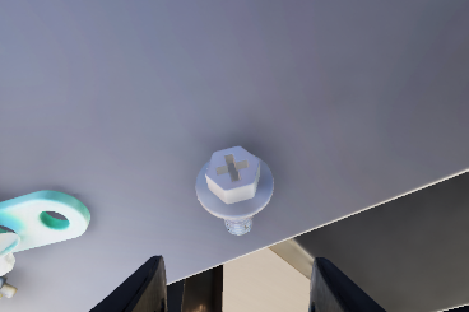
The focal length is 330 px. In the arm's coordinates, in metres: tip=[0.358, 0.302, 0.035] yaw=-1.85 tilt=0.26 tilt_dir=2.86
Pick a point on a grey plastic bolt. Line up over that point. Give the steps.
Grey plastic bolt: pixel (237, 184)
Going straight down, the gripper lands at: (235, 190)
Error right in the image ≈ 0.000 m
Error up in the image ≈ 0.002 m
Image right, in the arm's axes = (cos(yaw), sin(yaw)) = (cos(-1.85), sin(-1.85)) = (-0.276, -0.961)
Image up, in the arm's axes = (-sin(yaw), cos(yaw)) = (0.961, -0.276)
Move = error right * image right + error up * image up = 0.000 * (-0.276, -0.961) + 0.002 * (0.961, -0.276) = (0.002, -0.001) m
New position = tip + move = (0.358, 0.302) + (0.002, -0.001) = (0.360, 0.301) m
Length of the move = sqrt(0.002^2 + (-0.001)^2) = 0.002 m
Lined up before moving (within 0.02 m)? 0.002 < 0.02, so yes
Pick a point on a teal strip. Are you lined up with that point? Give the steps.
Teal strip: pixel (36, 222)
Going straight down, the gripper lands at: (235, 190)
Error right in the image ≈ -0.106 m
Error up in the image ≈ -0.046 m
Image right, in the arm's axes = (cos(yaw), sin(yaw)) = (cos(-1.85), sin(-1.85)) = (-0.276, -0.961)
Image up, in the arm's axes = (-sin(yaw), cos(yaw)) = (0.961, -0.276)
Move = error right * image right + error up * image up = -0.106 * (-0.276, -0.961) + (-0.046) * (0.961, -0.276) = (-0.015, 0.115) m
New position = tip + move = (0.358, 0.302) + (-0.015, 0.115) = (0.343, 0.417) m
Length of the move = sqrt((-0.015)^2 + 0.115^2) = 0.116 m
Lined up (within 0.02 m)? 0.116 >= 0.02, so no
